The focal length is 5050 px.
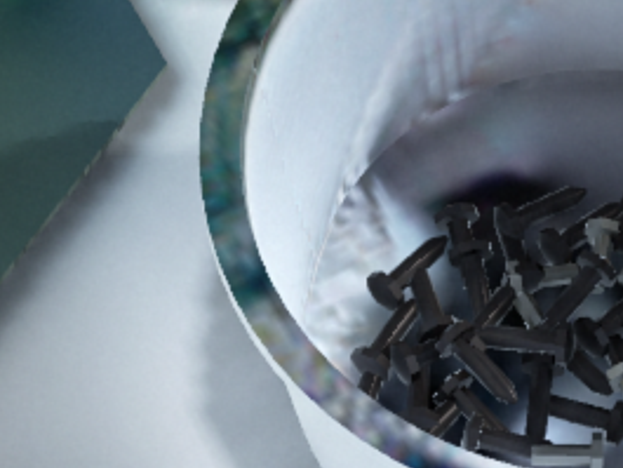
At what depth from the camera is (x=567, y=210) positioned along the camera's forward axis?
26.13 inches

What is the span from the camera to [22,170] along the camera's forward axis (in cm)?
66.8

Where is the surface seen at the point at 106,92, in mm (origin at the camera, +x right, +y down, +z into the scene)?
(-27, -19, 673)

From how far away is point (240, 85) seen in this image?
0.619m

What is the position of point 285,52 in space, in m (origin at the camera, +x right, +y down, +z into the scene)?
(-0.003, -0.023, 0.631)

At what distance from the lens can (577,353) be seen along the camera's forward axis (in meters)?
0.650

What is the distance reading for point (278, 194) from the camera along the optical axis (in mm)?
640

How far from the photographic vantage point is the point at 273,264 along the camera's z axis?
634mm

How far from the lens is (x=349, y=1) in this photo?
641mm

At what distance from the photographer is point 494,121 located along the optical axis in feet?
2.207

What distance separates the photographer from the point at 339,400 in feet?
1.962
